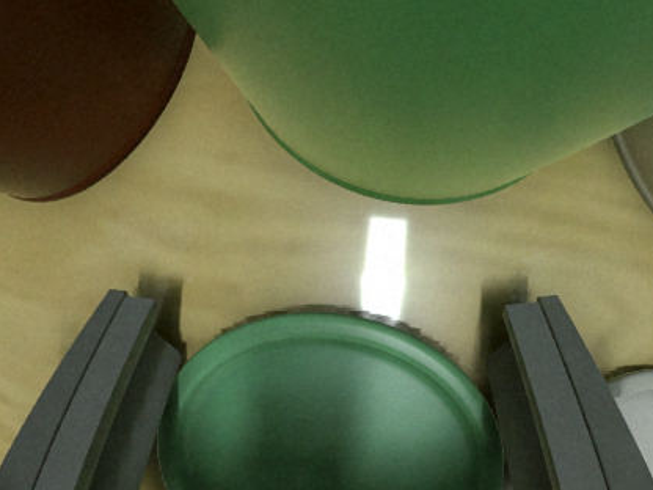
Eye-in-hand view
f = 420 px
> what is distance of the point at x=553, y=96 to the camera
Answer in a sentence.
From the lens, the point at x=553, y=96 is about 2.5 cm away.
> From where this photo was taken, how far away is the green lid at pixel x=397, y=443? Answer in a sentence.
The range from the camera to the green lid at pixel x=397, y=443 is 9.3 cm.
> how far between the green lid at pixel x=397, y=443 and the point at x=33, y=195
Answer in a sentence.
From the green lid at pixel x=397, y=443 to the point at x=33, y=195 it is 11.5 cm.
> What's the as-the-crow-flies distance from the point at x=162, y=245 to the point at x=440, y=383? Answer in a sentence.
The point at x=162, y=245 and the point at x=440, y=383 sit about 7.5 cm from each other.
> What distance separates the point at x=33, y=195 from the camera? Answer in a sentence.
The camera is separated from the point at x=33, y=195 by 9.8 cm.
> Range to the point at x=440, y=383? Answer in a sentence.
Seen from the camera, the point at x=440, y=383 lies at a depth of 8.9 cm.
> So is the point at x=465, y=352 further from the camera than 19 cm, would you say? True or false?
False.
